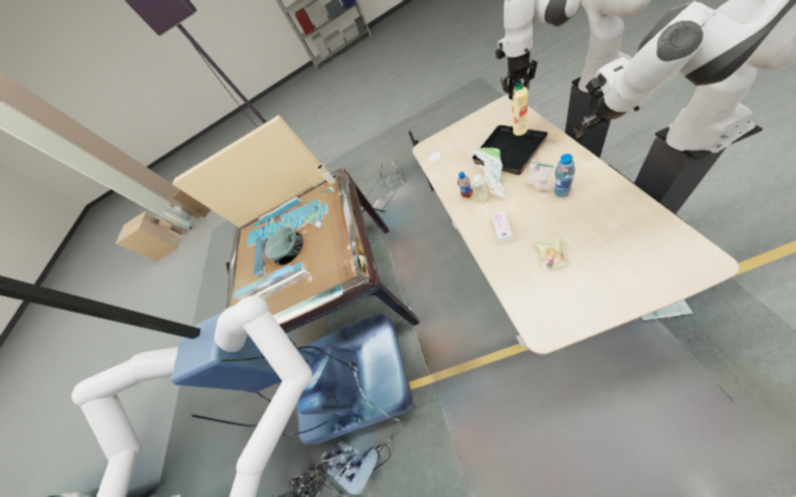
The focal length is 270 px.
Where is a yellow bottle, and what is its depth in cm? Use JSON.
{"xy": [520, 96], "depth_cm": 105.1}
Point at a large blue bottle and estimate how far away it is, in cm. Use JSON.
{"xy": [561, 172], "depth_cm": 105.7}
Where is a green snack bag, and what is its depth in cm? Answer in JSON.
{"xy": [553, 255], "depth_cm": 103.4}
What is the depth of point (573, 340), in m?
0.897
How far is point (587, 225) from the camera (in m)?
1.069
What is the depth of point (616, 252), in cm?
98.1
